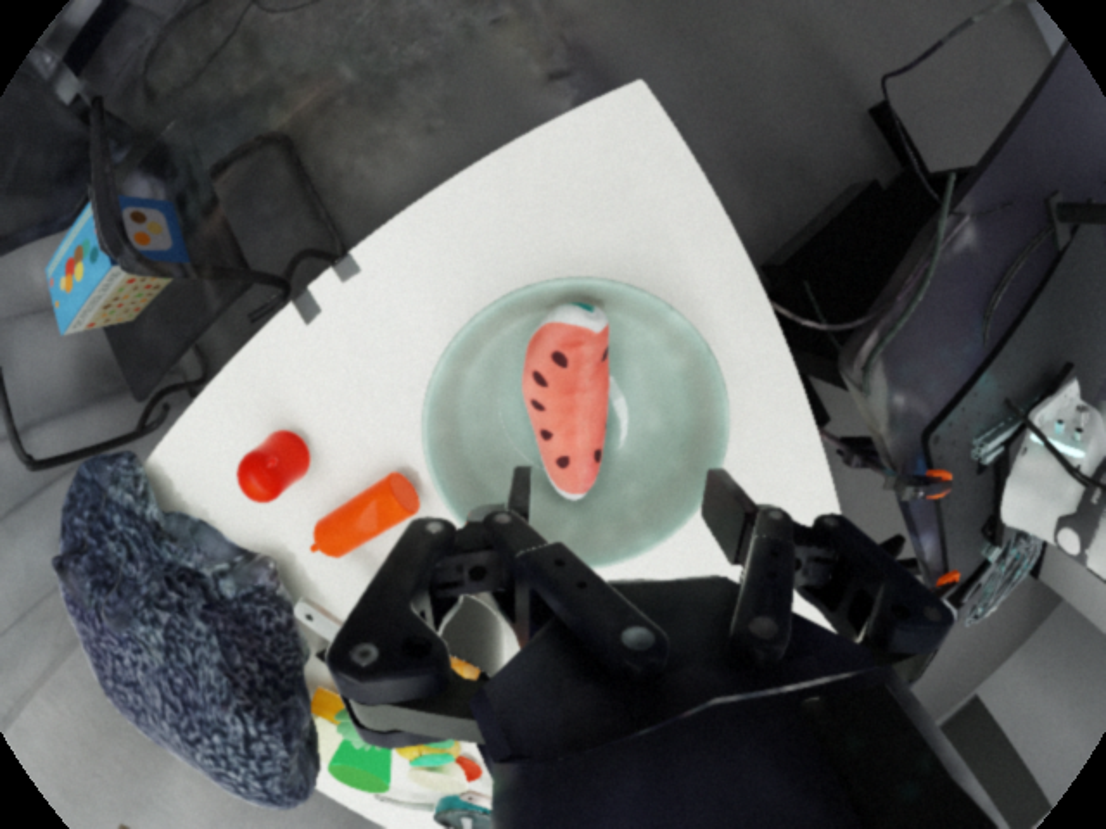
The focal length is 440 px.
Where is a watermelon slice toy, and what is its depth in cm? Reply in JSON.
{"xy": [559, 417], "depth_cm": 25.5}
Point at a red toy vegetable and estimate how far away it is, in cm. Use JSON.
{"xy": [266, 475], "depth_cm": 26.2}
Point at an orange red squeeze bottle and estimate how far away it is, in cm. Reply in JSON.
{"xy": [384, 506], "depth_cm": 29.5}
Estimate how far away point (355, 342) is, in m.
0.294
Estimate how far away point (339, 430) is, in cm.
31.3
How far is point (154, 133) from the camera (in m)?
0.796
